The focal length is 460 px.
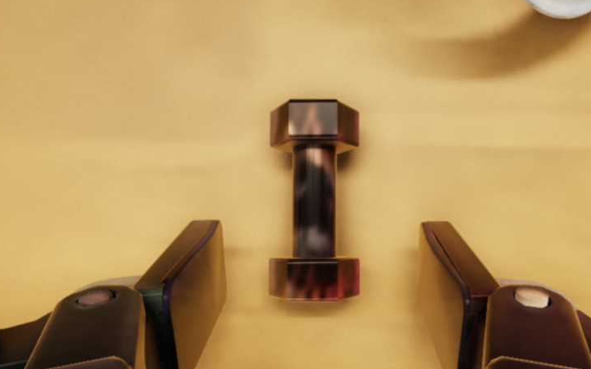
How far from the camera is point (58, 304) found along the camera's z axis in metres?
0.066

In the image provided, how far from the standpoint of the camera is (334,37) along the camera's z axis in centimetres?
13.2

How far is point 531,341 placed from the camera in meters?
0.052

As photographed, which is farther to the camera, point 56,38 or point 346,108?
point 56,38

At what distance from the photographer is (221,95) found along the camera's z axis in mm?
132

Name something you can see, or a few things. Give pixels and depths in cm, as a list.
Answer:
- small dark dumbbell [313, 258]: 10.6 cm

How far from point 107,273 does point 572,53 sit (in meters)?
0.143

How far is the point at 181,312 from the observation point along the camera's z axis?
3.17 inches

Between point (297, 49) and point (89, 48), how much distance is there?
0.193ft

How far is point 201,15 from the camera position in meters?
0.135

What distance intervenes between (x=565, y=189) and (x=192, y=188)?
103 millimetres

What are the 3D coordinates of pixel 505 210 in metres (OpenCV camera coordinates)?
(0.058, 0.007, 0.122)

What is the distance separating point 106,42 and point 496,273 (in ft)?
0.415

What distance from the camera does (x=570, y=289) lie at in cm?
11.8

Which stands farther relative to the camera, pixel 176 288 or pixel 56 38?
pixel 56 38

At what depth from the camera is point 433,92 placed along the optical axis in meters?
0.128

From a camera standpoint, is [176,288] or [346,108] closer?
[176,288]

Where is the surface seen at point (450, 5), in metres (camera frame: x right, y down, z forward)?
(0.044, -0.051, 0.130)
